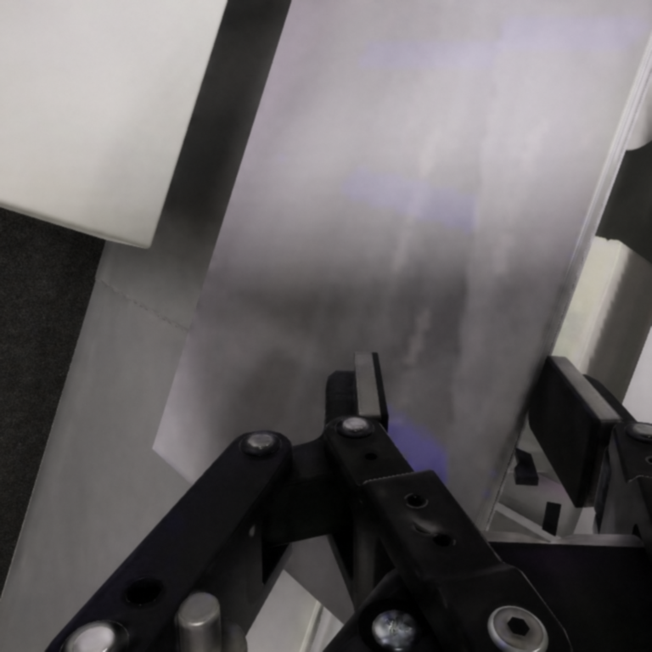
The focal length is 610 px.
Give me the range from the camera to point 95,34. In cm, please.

14.5

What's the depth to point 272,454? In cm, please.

11.2

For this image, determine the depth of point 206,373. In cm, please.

25.0

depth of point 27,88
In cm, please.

13.9

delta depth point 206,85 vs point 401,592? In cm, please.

59.8

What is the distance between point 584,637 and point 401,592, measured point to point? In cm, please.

2.3

